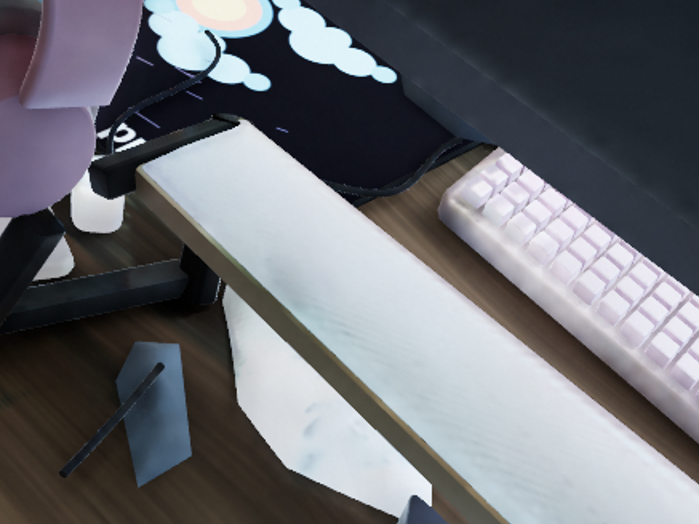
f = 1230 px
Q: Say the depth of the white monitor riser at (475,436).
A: 18.7 inches
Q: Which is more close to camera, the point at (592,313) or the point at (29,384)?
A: the point at (29,384)
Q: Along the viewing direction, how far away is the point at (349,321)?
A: 19.8 inches
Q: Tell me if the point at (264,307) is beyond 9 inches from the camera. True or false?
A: true
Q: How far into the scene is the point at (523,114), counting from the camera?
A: 19.4 inches
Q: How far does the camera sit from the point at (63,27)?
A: 17.7 inches
